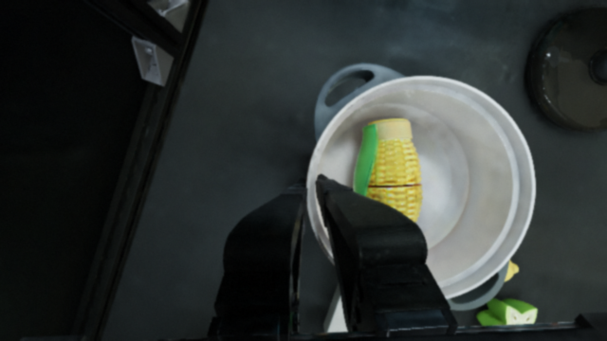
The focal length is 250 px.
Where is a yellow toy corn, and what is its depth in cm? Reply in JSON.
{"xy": [402, 152], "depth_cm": 14.8}
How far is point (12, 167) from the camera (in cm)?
14.8
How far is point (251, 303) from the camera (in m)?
0.064
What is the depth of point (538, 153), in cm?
24.8
